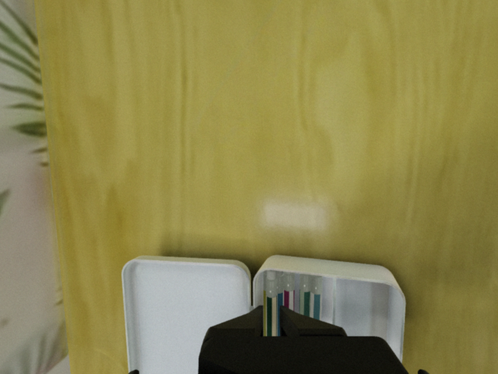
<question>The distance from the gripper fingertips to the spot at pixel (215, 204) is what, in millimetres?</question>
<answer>85</answer>
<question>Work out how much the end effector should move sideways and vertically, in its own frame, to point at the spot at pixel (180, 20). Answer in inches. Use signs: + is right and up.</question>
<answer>(-2.5, 7.9)</answer>
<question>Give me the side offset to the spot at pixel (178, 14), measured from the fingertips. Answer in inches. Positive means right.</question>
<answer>-2.6</answer>
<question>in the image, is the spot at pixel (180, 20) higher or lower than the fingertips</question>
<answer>higher</answer>
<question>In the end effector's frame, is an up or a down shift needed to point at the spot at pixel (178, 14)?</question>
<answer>up</answer>
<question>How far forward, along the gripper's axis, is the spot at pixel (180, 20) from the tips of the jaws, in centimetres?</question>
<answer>1.9</answer>
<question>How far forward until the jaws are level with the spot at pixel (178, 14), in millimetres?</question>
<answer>19</answer>
